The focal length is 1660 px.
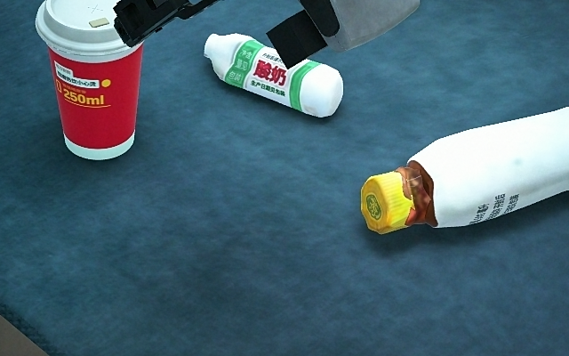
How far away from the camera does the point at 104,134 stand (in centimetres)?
126.0

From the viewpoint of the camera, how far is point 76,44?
1195 millimetres

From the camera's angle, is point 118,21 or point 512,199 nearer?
point 118,21

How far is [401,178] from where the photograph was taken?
1.204 metres

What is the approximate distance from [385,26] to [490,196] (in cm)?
27.8

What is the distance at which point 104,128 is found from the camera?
4.119 ft

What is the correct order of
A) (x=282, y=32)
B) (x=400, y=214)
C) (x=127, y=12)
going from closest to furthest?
(x=282, y=32), (x=127, y=12), (x=400, y=214)

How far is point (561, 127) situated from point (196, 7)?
339mm

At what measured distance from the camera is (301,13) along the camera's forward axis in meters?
0.963

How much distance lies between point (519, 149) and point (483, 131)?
0.032 metres

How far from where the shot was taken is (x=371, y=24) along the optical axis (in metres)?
0.956

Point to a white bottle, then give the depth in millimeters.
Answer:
[526, 168], 1216 millimeters

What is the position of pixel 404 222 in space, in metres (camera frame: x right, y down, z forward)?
(0.087, 0.032, 1.202)

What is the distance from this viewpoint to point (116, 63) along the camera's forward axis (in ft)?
3.982

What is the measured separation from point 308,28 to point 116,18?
17.2 centimetres

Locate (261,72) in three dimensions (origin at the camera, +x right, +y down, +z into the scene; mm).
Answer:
(-18, -84, 1329)

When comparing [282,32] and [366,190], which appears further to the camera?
[366,190]

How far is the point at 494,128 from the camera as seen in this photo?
48.61 inches
